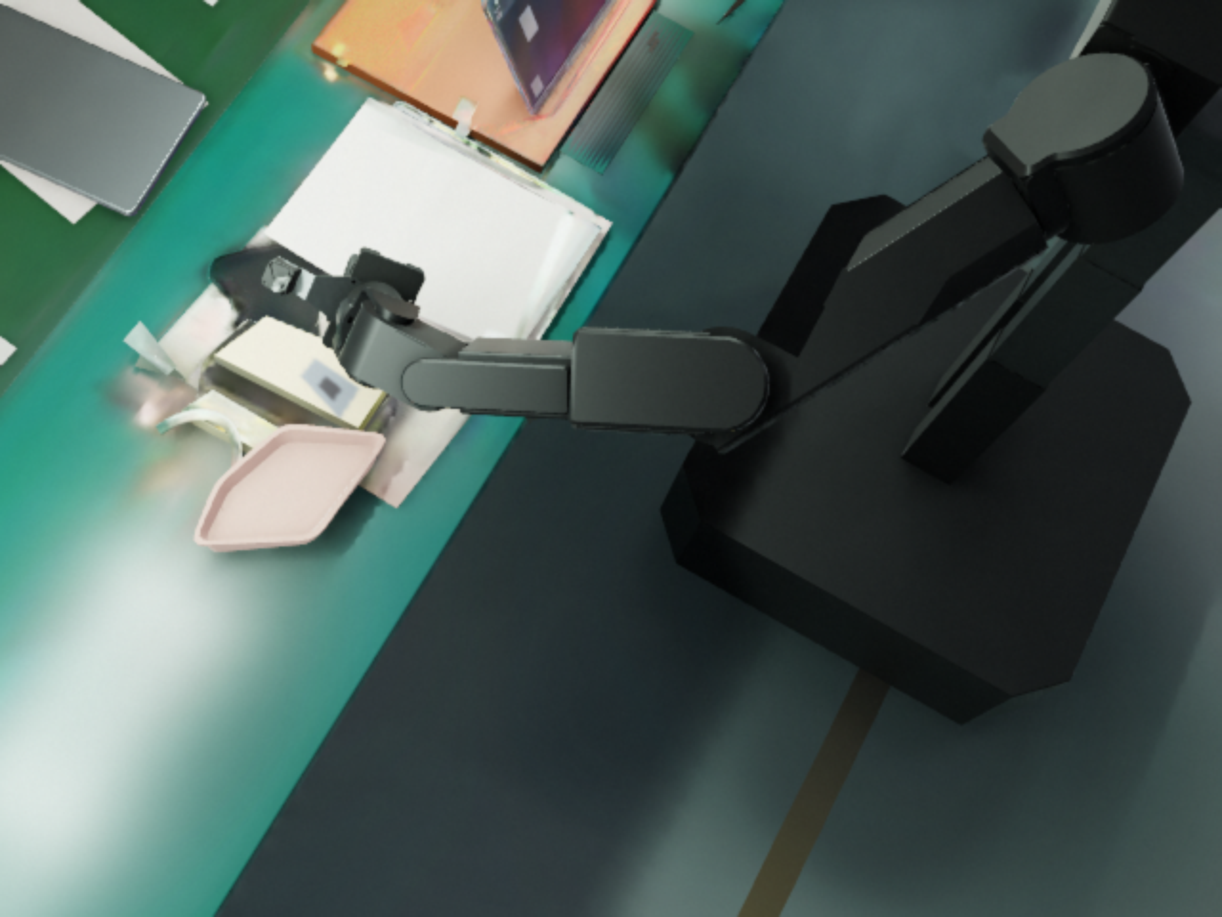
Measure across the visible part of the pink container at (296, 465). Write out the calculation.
Real size ≈ 10.5 cm
Opposite edges: (244, 455), (329, 519)
Size in pixels = sqrt((329 - 244)^2 + (519 - 455)^2) = 106 px
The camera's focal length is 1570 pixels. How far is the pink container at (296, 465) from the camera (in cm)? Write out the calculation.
Distance from the camera = focal length * real size / size in pixels = 1570 * 10.5 / 106 = 155.5 cm
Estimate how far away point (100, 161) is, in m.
1.68
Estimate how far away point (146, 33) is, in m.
1.75
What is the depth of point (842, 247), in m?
2.33
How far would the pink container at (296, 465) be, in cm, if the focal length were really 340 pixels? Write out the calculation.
Distance from the camera = focal length * real size / size in pixels = 340 * 10.5 / 106 = 33.7 cm
